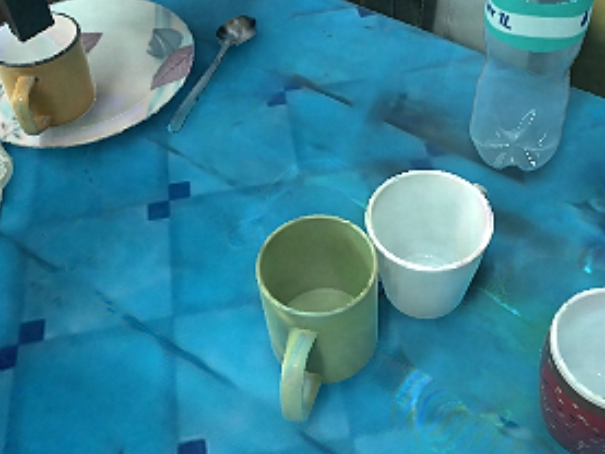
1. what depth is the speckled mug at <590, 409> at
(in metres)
The camera is 0.448 m from the speckled mug at <590, 409>.
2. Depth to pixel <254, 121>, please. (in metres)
Roughly 0.729 m from the viewpoint.
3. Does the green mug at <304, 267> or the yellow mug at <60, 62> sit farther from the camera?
It would be the yellow mug.
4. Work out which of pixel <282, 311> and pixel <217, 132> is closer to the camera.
The nearer one is pixel <282, 311>.
